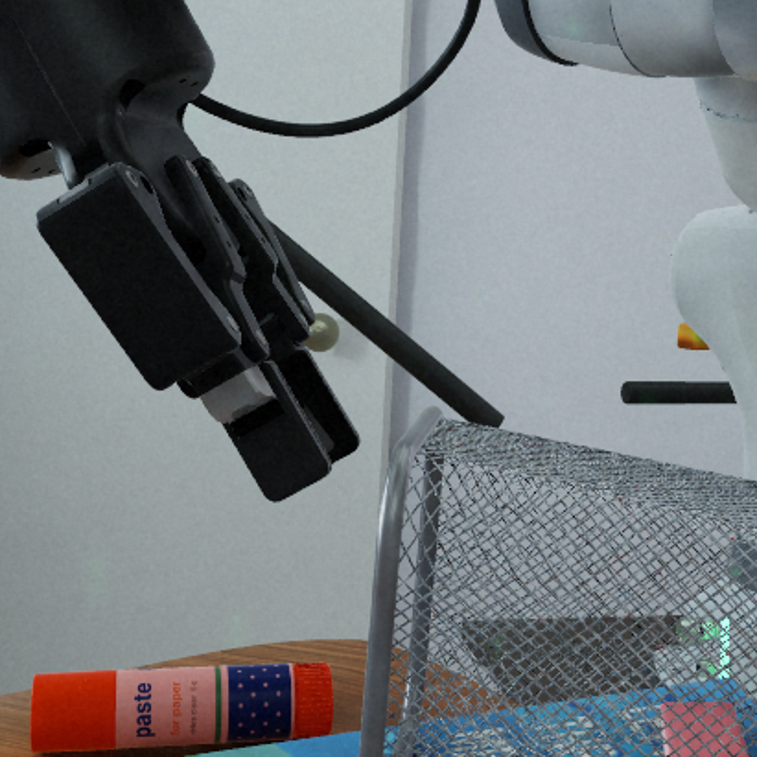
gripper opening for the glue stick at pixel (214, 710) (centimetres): 2.7
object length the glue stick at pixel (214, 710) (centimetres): 9.5
